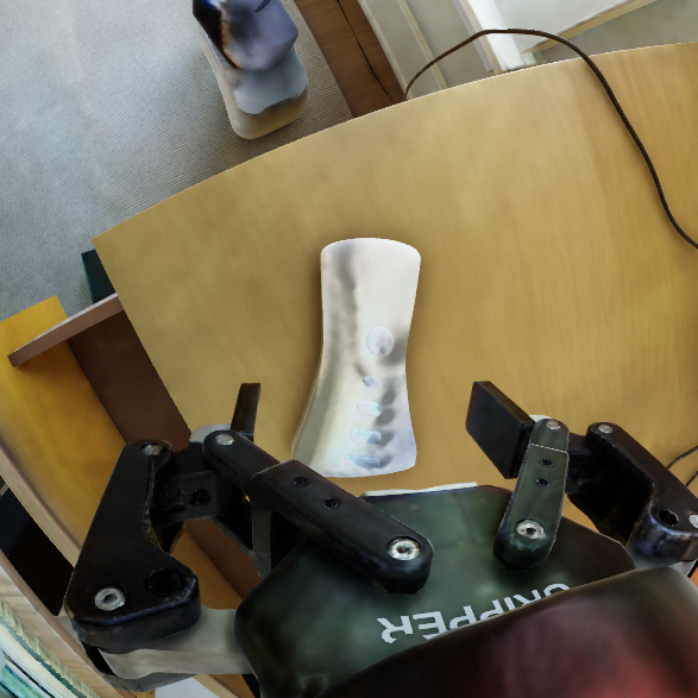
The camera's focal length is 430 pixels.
depth of pixel (376, 375)
A: 46 mm
B: 95 mm
C: 195 mm
C
distance from camera to the white controller seen at (371, 284)?
A: 260 mm
B: 181 mm
B
which is deeper the black cable seen at (653, 173) or the upright appliance seen at (250, 83)
A: the black cable
B: the upright appliance
B
Next: pixel (243, 188) or pixel (693, 299), which is closer to the camera?
A: pixel (693, 299)
B: pixel (243, 188)
B
checking depth order, pixel (689, 233) or pixel (533, 75) nearer the camera?
A: pixel (689, 233)
B: pixel (533, 75)
B
